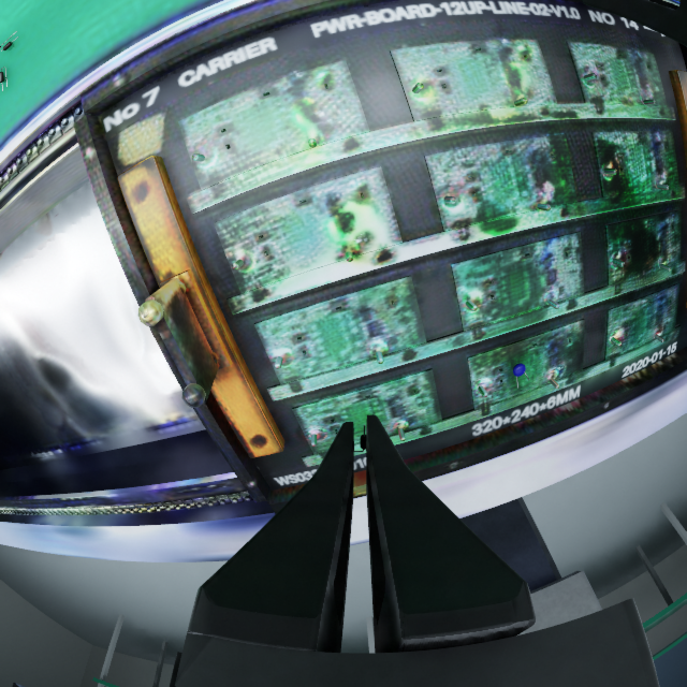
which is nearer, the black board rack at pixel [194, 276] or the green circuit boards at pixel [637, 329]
The black board rack
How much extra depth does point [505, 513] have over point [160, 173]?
290 mm
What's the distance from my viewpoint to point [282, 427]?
168 mm
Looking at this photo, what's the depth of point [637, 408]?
171 mm
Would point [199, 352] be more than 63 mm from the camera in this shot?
Yes
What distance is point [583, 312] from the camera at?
147 mm
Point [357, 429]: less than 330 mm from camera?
Yes
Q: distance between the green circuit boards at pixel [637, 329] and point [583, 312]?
48 mm
